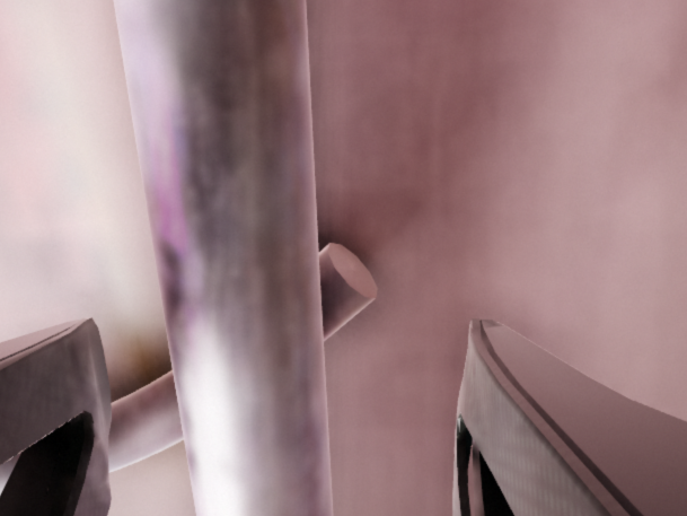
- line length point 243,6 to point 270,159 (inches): 0.6
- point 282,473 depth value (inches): 4.0
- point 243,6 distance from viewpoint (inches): 2.9
